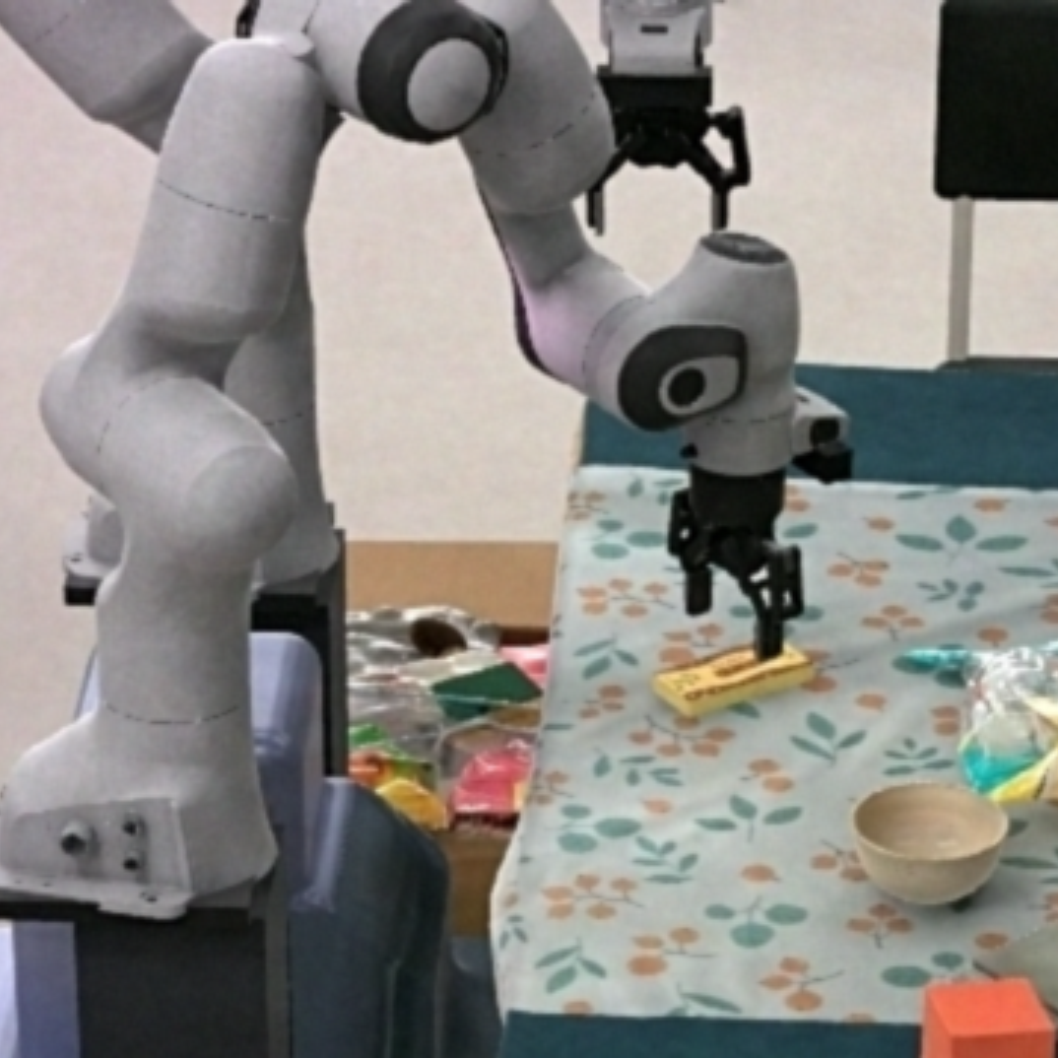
What's the beige bowl's width?
Approx. 0.4 ft
What depth would a depth sensor at the camera report for the beige bowl?
Approx. 13.4 ft
How much distance separates the camera from the salmon-pink cube?
Approx. 12.3 ft
